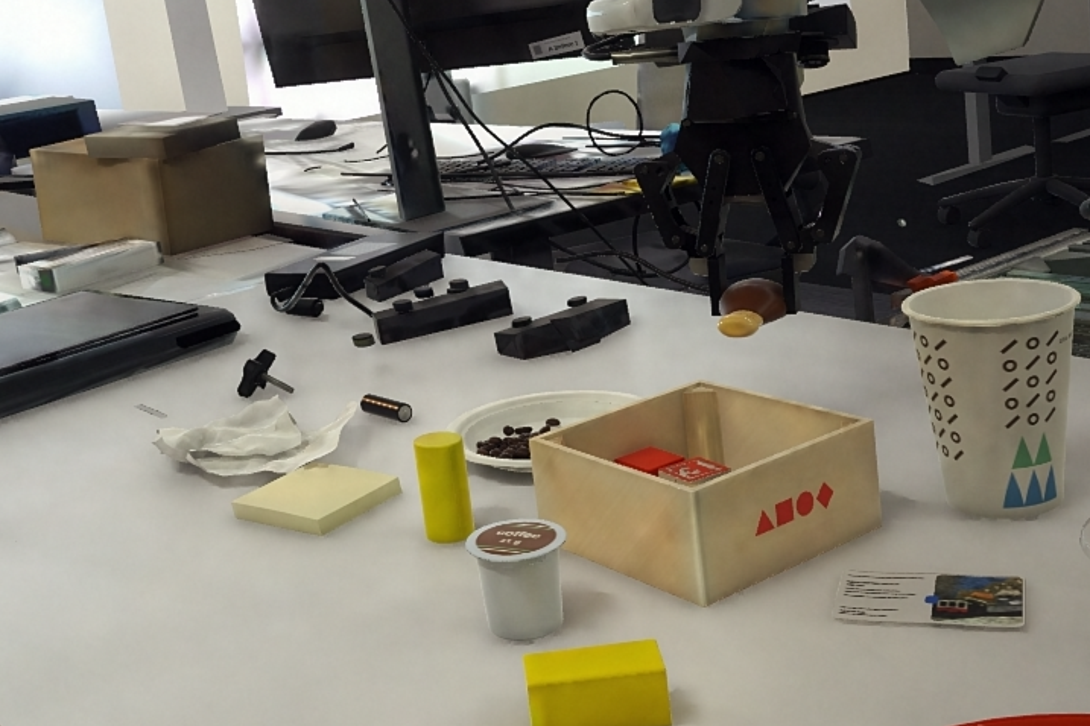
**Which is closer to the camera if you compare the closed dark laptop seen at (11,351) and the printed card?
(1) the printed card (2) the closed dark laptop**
(1) the printed card

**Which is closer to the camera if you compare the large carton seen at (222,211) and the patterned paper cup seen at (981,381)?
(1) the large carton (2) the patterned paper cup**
(2) the patterned paper cup

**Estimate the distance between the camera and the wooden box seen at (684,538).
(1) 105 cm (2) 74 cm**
(2) 74 cm

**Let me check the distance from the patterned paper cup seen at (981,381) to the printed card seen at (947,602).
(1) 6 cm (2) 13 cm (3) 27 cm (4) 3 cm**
(2) 13 cm

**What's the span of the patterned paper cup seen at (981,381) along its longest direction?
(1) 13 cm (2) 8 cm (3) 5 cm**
(1) 13 cm

